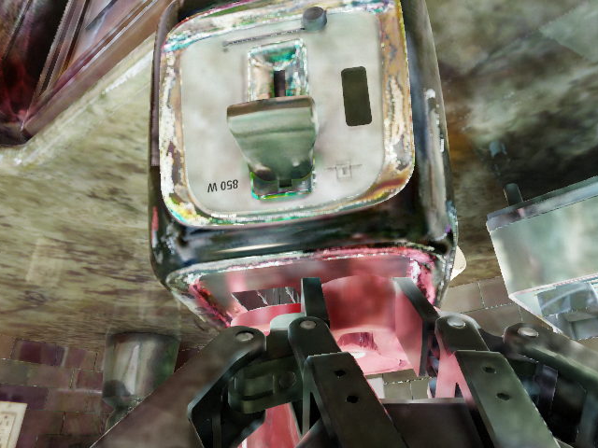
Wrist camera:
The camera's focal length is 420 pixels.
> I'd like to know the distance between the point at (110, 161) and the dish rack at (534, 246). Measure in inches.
15.7
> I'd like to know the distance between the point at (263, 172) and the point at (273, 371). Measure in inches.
3.9
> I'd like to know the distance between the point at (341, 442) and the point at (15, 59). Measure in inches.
23.1
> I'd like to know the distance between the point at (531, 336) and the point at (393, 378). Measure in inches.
26.6
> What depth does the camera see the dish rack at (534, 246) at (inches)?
14.7
